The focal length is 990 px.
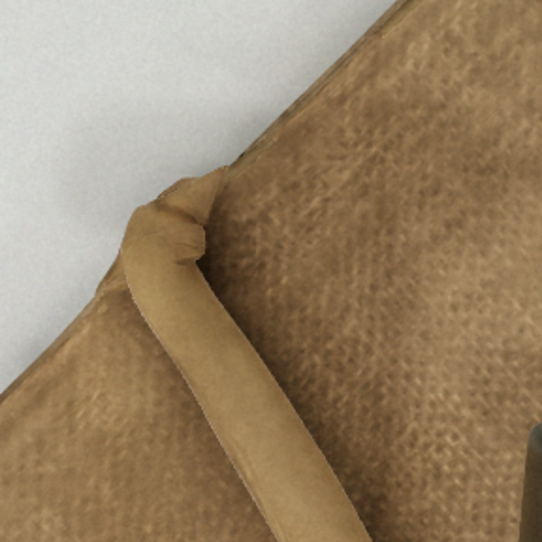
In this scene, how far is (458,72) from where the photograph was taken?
19.9cm

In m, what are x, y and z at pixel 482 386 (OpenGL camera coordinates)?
(0.043, -0.024, -0.198)

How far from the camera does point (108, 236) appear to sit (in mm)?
228

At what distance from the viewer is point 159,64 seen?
228 mm

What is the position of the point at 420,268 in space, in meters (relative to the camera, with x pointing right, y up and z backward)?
(0.030, 0.000, -0.198)

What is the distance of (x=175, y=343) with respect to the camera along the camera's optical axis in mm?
172

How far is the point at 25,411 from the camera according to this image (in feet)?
0.596

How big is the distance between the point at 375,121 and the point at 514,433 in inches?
2.71

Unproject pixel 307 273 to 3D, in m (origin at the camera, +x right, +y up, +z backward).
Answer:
(0.007, -0.001, -0.193)

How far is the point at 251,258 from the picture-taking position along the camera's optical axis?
7.47 inches

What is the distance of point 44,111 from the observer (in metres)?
0.228

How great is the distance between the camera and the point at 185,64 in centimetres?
22.8

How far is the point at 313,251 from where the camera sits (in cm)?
19.3
